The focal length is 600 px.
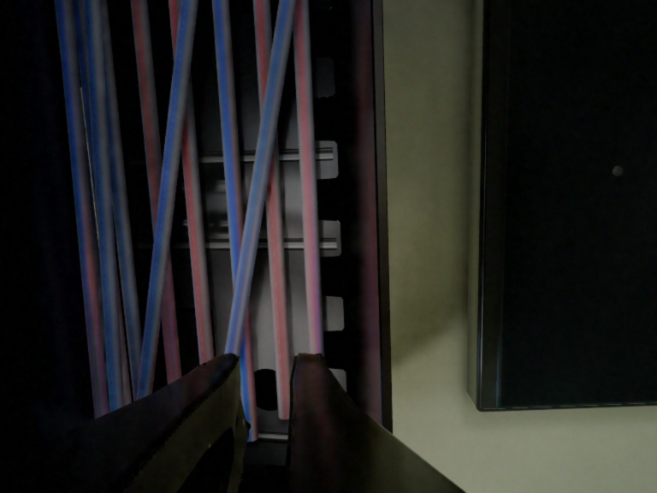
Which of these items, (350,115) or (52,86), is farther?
(52,86)

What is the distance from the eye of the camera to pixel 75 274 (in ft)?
0.764

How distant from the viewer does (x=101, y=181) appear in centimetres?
22.1

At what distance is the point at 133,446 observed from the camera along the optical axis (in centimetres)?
6.0

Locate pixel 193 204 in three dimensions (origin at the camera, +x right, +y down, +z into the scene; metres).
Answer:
(-0.050, -0.016, 0.222)

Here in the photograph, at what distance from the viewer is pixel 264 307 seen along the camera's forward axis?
23.1cm

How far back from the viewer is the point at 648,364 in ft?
0.917

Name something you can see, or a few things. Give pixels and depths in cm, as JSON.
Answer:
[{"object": "blue-striped drinking straw", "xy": [97, 131], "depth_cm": 21.8}, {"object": "pink-striped straw", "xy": [203, 340], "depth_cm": 23.2}]

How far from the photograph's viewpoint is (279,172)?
217mm

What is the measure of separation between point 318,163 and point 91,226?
9.0cm

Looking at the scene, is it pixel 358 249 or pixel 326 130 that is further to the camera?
pixel 326 130

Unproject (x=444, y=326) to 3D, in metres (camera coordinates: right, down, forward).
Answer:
(0.059, 0.040, 0.305)

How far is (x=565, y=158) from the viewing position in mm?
261

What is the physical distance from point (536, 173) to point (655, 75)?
0.207 ft

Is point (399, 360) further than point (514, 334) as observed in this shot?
Yes

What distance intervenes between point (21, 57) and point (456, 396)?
0.806 feet

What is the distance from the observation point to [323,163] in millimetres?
216

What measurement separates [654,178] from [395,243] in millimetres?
118
